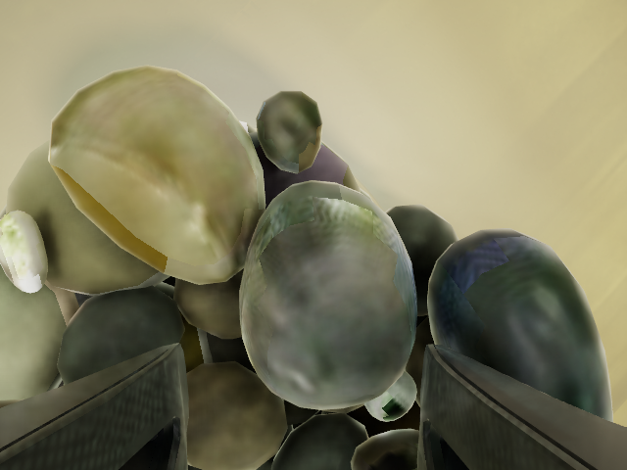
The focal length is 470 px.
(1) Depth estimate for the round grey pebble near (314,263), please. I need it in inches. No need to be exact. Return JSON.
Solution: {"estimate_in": 3}
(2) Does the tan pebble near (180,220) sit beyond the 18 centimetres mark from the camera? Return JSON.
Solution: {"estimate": false}
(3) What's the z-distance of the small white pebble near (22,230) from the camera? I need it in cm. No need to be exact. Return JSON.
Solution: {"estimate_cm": 9}
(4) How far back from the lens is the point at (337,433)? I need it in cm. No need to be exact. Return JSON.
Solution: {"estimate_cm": 12}
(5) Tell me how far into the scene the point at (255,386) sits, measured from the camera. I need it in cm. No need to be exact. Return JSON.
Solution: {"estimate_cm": 11}
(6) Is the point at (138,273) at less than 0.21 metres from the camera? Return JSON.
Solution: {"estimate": true}
